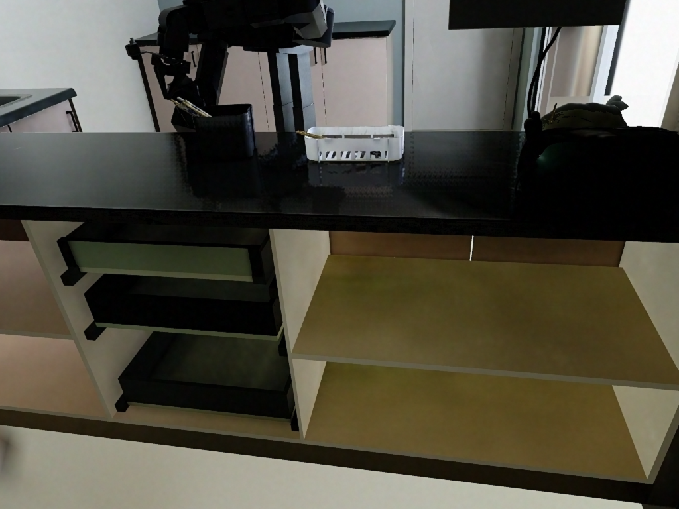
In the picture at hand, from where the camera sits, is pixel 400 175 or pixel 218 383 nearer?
pixel 400 175

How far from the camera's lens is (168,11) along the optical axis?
116.8 centimetres

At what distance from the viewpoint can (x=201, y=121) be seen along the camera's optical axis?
1300 mm

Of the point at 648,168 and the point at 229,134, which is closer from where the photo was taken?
the point at 648,168

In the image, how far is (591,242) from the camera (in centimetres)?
152.1

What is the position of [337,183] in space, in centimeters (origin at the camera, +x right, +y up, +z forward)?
(-0.5, 16.6, 117.4)

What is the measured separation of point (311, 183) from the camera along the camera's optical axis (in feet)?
3.883

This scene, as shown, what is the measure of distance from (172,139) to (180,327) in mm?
589

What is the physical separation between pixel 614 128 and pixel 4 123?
6.851 ft

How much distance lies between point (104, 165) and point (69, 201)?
0.763 feet

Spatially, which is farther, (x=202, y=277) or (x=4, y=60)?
(x=4, y=60)

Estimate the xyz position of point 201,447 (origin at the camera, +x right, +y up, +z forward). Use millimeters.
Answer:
(-432, -606, 1567)

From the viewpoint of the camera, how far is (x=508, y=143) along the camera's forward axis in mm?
1336

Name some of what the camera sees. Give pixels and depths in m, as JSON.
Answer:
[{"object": "black chopstick holder", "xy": [234, 138], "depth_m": 1.323}, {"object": "white slotted tray", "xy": [395, 142], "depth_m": 1.240}]

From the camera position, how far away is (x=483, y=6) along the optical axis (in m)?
0.792

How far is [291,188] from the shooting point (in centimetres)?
116.7

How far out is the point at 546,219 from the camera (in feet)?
3.175

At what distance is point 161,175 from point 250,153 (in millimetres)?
240
